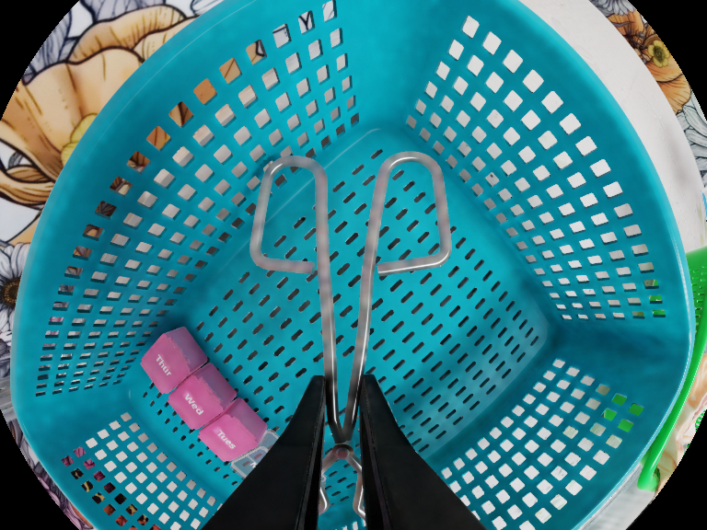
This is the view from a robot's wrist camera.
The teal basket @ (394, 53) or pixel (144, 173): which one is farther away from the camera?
the teal basket @ (394, 53)

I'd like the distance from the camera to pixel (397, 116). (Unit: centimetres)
roughly 13.2 cm

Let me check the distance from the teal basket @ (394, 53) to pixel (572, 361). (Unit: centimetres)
roughly 20.7 cm

